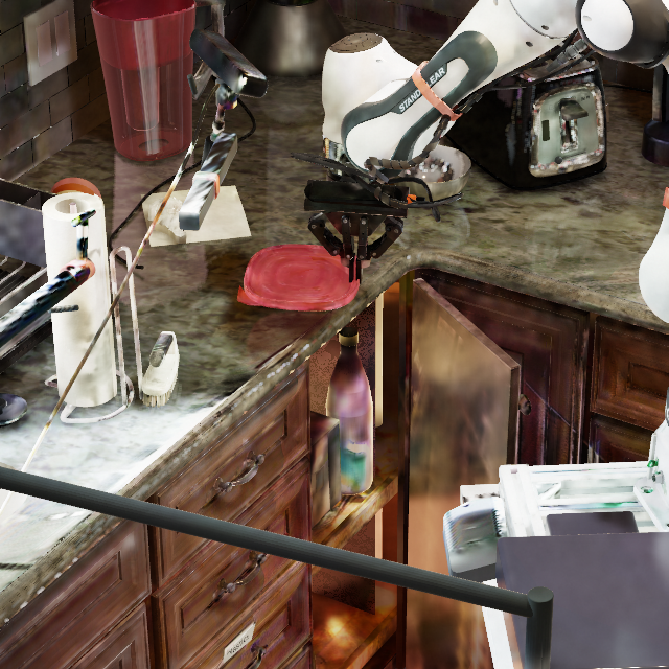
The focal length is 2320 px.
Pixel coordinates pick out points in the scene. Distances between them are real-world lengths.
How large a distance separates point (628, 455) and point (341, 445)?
1.539ft

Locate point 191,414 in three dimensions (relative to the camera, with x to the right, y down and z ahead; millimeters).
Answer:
(-183, 103, 2976)

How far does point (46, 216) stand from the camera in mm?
2849

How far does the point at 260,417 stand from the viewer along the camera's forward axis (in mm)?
3099

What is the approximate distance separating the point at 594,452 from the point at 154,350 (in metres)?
0.744

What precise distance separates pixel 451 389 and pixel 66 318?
676 millimetres

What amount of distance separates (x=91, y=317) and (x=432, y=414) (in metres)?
0.700

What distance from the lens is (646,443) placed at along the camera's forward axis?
3.317 m

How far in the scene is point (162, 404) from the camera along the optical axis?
299.1 centimetres

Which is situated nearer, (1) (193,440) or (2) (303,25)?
(1) (193,440)

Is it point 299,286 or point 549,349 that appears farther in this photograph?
point 549,349

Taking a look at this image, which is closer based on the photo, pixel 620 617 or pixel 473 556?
pixel 620 617

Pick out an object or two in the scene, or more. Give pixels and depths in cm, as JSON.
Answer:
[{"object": "red square lid", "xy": [290, 282], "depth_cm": 314.3}]

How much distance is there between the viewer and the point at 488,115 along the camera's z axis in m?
3.472

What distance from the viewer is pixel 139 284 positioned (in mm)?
3255

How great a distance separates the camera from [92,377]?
295.5 cm

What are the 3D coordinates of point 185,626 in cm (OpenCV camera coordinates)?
(-19.9, 39.0, 309.8)

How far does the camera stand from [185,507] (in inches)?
118.44
